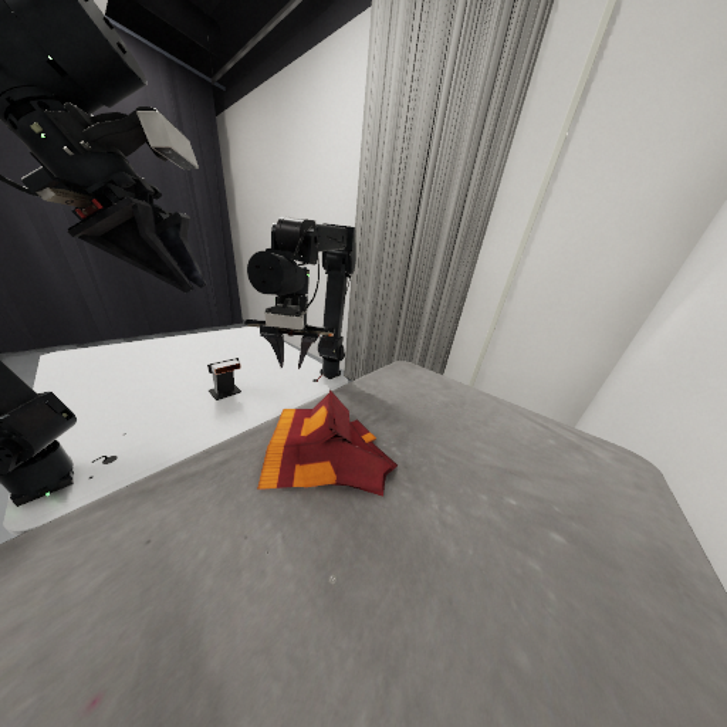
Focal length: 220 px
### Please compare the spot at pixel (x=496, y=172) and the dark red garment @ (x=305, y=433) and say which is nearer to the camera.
the dark red garment @ (x=305, y=433)

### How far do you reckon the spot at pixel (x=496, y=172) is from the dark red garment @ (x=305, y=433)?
152.3cm

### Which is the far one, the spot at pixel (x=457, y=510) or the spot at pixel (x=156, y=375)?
the spot at pixel (x=156, y=375)

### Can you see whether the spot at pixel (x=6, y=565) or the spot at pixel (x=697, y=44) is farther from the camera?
the spot at pixel (x=697, y=44)

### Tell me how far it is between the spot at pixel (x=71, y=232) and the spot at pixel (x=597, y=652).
69.1cm

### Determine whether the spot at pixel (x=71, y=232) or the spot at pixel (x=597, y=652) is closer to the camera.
the spot at pixel (x=71, y=232)

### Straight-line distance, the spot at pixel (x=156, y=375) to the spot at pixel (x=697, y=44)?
204.8cm

